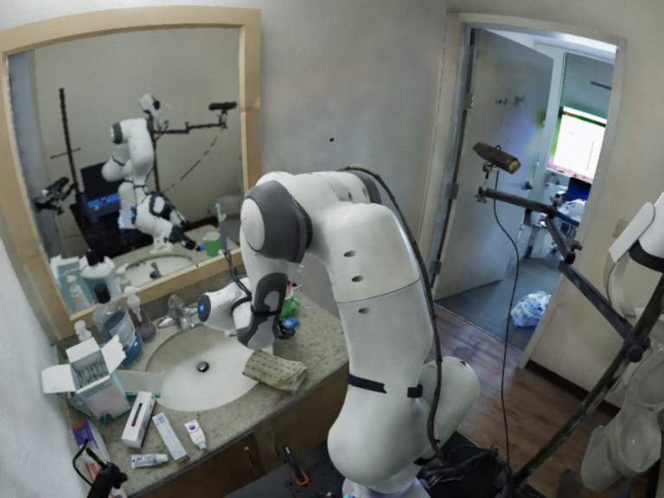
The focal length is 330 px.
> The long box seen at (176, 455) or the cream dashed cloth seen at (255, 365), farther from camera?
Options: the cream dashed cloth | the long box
the cream dashed cloth
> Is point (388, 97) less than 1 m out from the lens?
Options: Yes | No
No
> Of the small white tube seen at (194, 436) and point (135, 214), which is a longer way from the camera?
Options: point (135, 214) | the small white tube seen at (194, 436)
point (135, 214)
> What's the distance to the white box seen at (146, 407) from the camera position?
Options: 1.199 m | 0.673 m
0.673 m
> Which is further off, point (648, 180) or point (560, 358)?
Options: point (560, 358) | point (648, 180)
point (560, 358)
